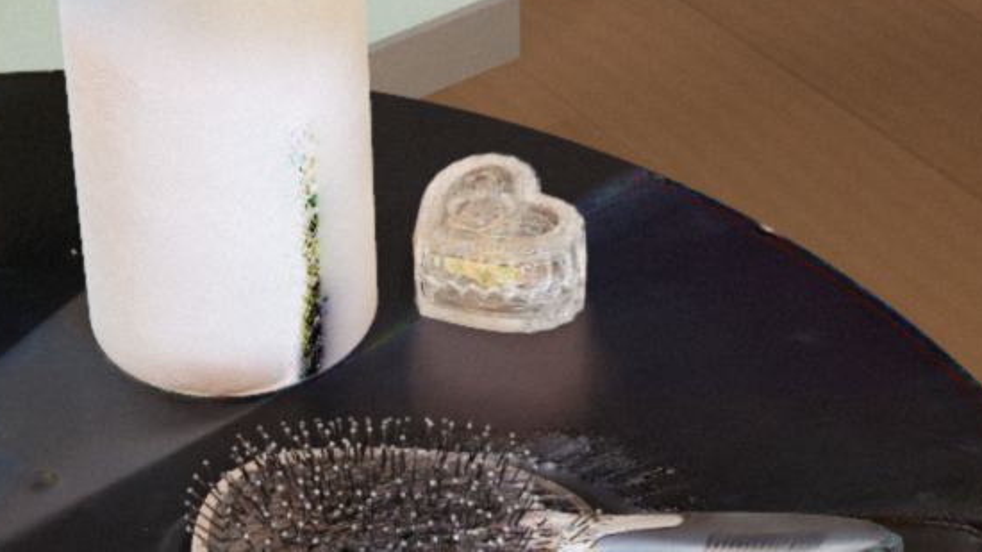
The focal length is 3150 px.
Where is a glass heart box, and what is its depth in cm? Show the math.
Position in the image: (447, 293)
Edges: (416, 300), (585, 296)
Apparent span = sqrt((585 - 416)**2 + (300 - 296)**2) = 169 px
Physical span ~ 7.2 cm
Depth = focal length * physical span / apparent span = 3150 * 7.2 / 169 = 134.2 cm
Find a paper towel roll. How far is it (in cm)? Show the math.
Position in the image: (238, 72)
Edges: (67, 90), (369, 75)
Apparent span = sqrt((369 - 67)**2 + (90 - 75)**2) = 302 px
Physical span ~ 12.3 cm
Depth = focal length * physical span / apparent span = 3150 * 12.3 / 302 = 128.3 cm
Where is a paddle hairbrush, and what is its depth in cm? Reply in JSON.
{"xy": [504, 502], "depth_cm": 122.1}
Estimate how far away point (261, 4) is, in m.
1.225
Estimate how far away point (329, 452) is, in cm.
125.1
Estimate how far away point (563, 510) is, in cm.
122.3
